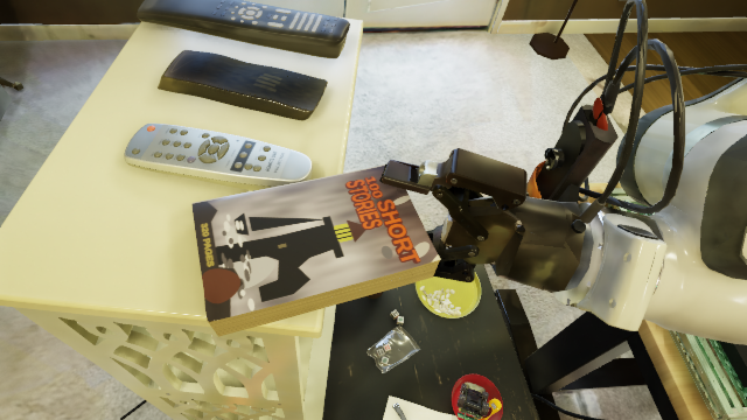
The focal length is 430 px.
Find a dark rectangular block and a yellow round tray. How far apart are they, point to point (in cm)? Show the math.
Dark rectangular block: at (283, 99), depth ≈ 43.1 cm
Yellow round tray: at (467, 302), depth ≈ 115.8 cm
Gap in the image plane ≈ 49.6 cm
Depth gap = 115.8 - 43.1 = 72.7 cm
Total distance = √(gap in the image plane² + depth gap²) = √(49.6² + 72.7²) = 88.0 cm
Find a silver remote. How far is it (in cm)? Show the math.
Position in the image: (267, 172)
Edges: (129, 140), (311, 176)
Apparent size = √((311 - 129)² + (176 - 140)²) = 186 px
Physical size ≈ 16.7 cm
Distance from the camera = focal length · physical size / apparent size = 430 · 16.7 / 186 = 38.6 cm
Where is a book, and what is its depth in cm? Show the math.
Position in the image: (264, 284)
Edges: (201, 271), (417, 213)
Apparent size = √((417 - 201)² + (271 - 213)²) = 224 px
Physical size ≈ 17.1 cm
Distance from the camera = focal length · physical size / apparent size = 430 · 17.1 / 224 = 32.8 cm
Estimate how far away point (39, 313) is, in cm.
36.8
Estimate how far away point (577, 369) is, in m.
1.09
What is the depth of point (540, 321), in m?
1.60
